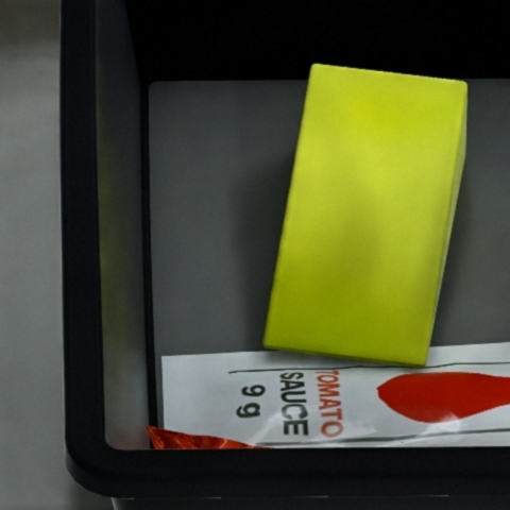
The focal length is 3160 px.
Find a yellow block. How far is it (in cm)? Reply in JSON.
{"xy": [333, 279], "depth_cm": 57.3}
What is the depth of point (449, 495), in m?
0.494
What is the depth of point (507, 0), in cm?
62.6
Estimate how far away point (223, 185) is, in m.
0.606
